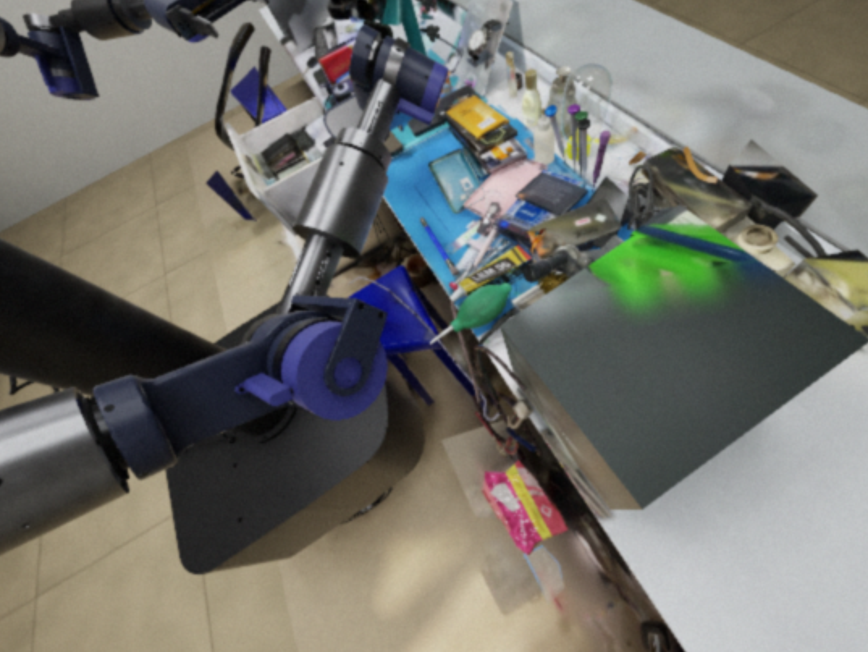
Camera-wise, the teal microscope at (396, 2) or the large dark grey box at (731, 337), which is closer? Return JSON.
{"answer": "large dark grey box"}
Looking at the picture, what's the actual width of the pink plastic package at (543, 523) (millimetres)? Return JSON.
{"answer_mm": 118}
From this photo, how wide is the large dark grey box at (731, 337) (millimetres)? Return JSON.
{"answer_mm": 249}
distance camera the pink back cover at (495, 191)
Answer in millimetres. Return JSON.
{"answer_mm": 673}
